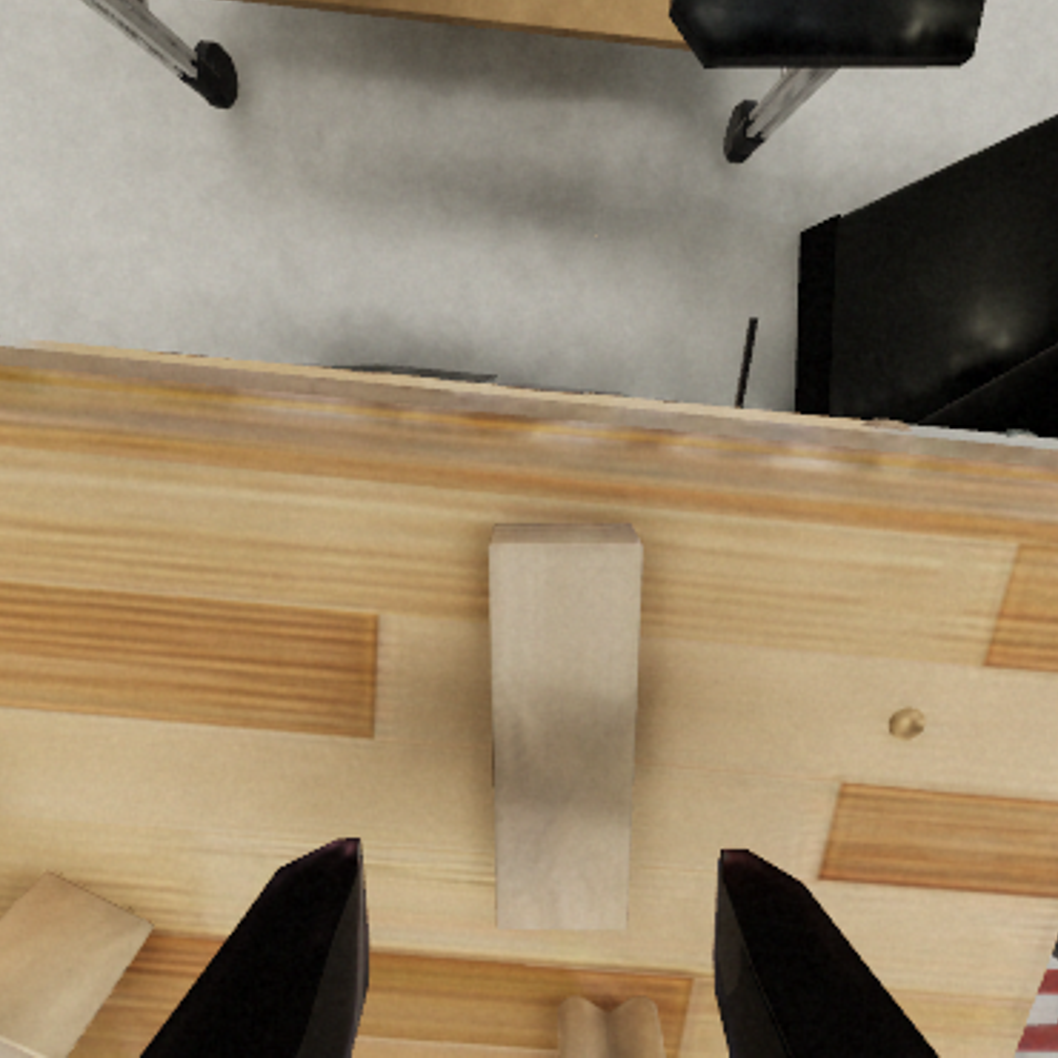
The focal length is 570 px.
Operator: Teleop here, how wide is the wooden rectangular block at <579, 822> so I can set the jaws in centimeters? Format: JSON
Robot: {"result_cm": 2.9}
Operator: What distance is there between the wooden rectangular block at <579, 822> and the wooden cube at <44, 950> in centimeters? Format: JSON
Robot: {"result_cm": 12.3}
